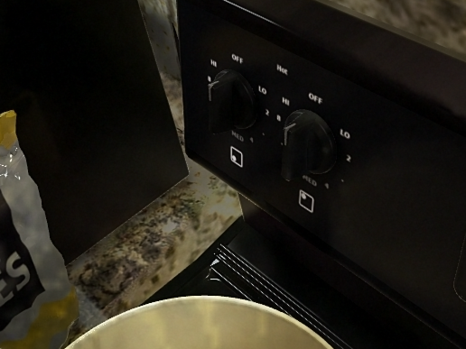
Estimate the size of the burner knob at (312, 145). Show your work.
True size ≈ 3.3 cm
Opposite edges: (282, 144), (336, 147)
Apparent size = √((336 - 282)² + (147 - 144)²) = 54 px
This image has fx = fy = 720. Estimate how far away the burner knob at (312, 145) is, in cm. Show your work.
Depth = focal length × true size / apparent size = 720 × 3.3 / 54 = 44.0 cm
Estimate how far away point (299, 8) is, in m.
0.459
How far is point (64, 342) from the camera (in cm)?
70.5
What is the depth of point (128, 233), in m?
0.814
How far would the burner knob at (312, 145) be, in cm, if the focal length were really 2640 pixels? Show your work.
Depth = focal length × true size / apparent size = 2640 × 3.3 / 54 = 161.3 cm
